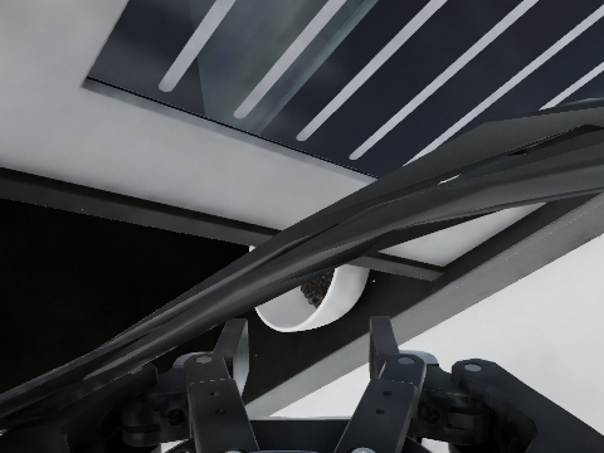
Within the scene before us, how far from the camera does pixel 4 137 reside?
19.6cm

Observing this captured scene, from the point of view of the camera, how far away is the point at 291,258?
83mm

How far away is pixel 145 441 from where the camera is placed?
0.15 metres

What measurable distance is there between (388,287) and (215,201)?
195 mm

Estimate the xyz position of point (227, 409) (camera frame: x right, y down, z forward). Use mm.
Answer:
(-17, 41, 125)

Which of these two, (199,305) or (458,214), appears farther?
(199,305)

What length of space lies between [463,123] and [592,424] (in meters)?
0.23

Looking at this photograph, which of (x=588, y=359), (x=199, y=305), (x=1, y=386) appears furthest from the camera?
(x=1, y=386)

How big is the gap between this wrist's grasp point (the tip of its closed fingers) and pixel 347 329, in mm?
231

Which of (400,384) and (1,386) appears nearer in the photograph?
(400,384)

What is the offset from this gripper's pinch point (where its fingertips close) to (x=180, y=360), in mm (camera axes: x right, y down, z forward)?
(-40, -2, -35)

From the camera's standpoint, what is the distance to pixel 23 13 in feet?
0.52

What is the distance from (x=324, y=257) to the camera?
0.08m

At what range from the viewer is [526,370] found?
0.40 meters

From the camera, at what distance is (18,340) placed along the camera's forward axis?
470 mm

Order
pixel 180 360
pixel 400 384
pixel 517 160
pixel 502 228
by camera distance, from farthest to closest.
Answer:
pixel 502 228 > pixel 180 360 > pixel 400 384 > pixel 517 160

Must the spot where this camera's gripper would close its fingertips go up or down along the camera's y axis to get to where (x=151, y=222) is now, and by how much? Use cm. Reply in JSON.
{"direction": "up", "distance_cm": 4.6}

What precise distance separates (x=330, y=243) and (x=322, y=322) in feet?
1.11

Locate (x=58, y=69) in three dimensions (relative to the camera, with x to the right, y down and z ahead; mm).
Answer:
(-77, -49, 177)

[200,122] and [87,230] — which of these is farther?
[87,230]

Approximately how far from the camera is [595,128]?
0.202 ft

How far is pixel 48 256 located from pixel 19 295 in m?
0.05

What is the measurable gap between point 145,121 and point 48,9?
0.05m

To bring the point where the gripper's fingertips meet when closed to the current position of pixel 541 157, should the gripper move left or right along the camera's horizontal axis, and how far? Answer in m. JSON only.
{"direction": "right", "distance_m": 0.024}

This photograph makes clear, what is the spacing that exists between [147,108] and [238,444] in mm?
130

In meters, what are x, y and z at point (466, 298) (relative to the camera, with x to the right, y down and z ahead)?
(0.127, 0.056, 0.424)

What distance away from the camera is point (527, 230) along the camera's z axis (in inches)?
12.99
